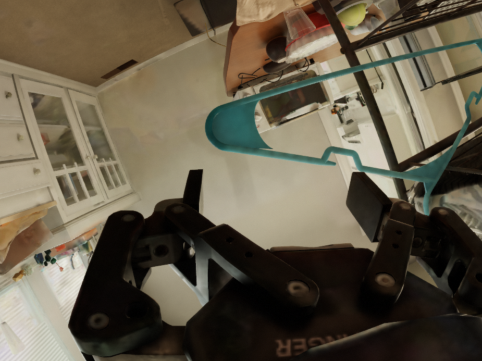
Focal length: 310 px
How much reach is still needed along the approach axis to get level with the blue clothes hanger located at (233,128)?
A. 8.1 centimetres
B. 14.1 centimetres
A
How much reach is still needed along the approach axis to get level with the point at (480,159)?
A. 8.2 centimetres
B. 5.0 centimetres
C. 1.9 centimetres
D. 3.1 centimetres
A
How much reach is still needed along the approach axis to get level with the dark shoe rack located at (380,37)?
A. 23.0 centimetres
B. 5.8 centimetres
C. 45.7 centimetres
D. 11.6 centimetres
A
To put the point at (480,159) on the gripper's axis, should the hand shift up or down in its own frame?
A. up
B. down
B
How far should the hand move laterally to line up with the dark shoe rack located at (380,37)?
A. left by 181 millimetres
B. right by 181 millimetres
B
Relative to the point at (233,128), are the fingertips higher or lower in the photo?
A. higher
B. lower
B
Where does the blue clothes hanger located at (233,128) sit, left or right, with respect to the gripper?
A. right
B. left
B
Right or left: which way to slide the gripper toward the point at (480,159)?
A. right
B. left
A
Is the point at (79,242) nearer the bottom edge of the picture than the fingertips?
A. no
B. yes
B
